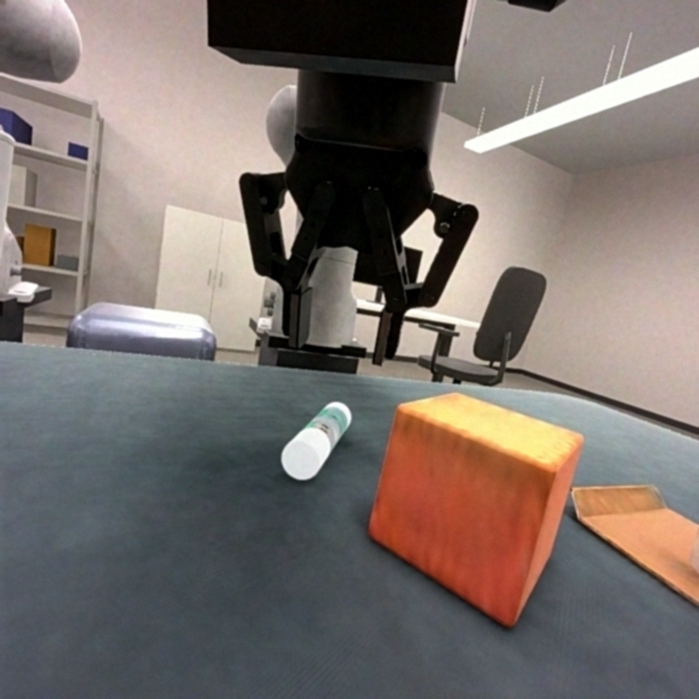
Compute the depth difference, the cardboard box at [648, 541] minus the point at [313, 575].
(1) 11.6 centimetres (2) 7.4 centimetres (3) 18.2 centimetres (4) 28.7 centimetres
(2)
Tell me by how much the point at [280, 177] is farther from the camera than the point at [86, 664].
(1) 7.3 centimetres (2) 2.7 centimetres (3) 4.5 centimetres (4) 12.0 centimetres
(4)
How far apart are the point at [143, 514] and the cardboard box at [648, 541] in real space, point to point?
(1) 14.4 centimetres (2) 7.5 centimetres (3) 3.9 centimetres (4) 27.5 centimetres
(4)
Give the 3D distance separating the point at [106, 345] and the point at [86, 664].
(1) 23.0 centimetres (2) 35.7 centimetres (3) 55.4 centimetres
(3)
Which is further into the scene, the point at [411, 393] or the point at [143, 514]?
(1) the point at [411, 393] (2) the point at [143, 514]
(1)
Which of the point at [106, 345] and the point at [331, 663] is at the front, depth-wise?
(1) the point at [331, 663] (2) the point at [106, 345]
(1)
